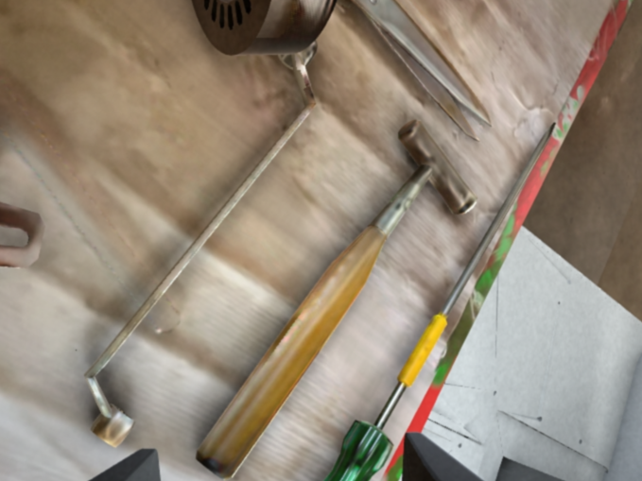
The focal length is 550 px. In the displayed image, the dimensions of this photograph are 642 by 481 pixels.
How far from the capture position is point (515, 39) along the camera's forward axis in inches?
15.23

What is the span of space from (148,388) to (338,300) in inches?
3.95

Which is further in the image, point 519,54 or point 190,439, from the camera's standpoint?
point 519,54

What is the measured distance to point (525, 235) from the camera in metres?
0.49

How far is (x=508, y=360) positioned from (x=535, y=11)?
0.28 metres

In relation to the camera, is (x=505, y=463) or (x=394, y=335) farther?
(x=505, y=463)

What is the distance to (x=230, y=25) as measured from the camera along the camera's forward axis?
9.33 inches

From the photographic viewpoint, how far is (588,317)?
0.53 meters

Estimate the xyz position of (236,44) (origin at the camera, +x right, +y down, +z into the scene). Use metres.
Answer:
(-0.036, -0.083, 0.233)

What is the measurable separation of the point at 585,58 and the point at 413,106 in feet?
0.61

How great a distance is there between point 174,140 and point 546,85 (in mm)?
283

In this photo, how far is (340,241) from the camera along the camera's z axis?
307mm

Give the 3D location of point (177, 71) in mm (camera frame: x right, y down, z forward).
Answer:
(-69, -81, 261)

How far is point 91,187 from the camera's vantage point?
0.24m

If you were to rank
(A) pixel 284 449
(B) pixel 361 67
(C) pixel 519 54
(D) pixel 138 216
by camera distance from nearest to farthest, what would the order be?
1. (D) pixel 138 216
2. (A) pixel 284 449
3. (B) pixel 361 67
4. (C) pixel 519 54

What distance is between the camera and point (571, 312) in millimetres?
518

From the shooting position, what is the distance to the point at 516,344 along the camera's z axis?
477mm
